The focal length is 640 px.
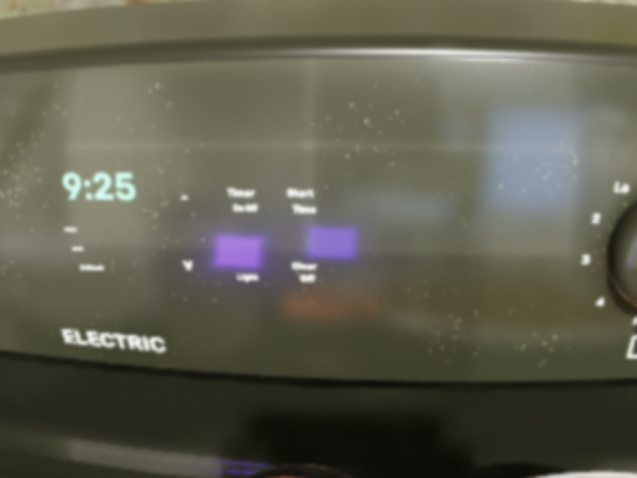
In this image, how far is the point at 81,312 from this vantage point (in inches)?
10.78

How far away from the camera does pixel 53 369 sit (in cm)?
35.8

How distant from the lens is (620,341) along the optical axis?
0.25 meters

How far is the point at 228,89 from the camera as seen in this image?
22.7 centimetres

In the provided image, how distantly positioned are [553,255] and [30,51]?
8.89 inches

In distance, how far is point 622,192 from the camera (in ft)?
0.72

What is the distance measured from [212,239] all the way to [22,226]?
8.8 cm

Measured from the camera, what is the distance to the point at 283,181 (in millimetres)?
236

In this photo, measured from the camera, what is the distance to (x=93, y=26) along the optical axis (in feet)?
0.84

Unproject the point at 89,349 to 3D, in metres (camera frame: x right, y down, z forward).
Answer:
(-0.108, 0.052, 0.284)

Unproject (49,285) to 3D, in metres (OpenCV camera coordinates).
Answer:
(-0.121, 0.022, 0.269)

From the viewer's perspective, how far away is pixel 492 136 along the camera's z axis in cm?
22.0

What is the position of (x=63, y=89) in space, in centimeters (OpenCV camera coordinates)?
(-10.2, -5.8, 23.5)

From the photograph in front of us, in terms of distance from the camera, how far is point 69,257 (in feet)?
0.86
